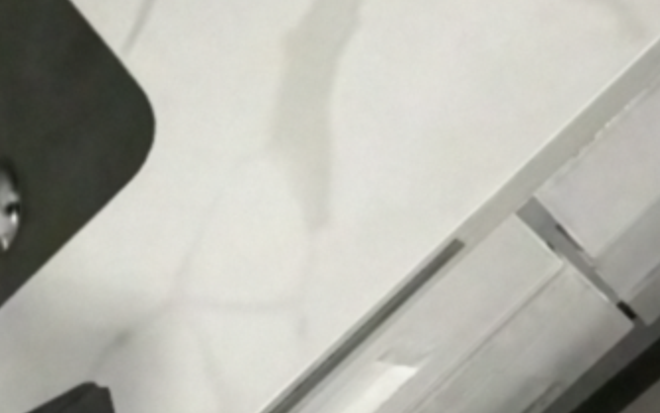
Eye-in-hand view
[request] What distance separates pixel (226,66) from the camera in inches?
[reply] ~13.6 inches
[request] How do pixel (277,400) and pixel (22,135) compare, which is closer to the camera?
[reply] pixel (277,400)
[request] Taking pixel (12,40) as the closer one, how much farther is pixel (552,360) in inches?
[reply] ~5.3 inches
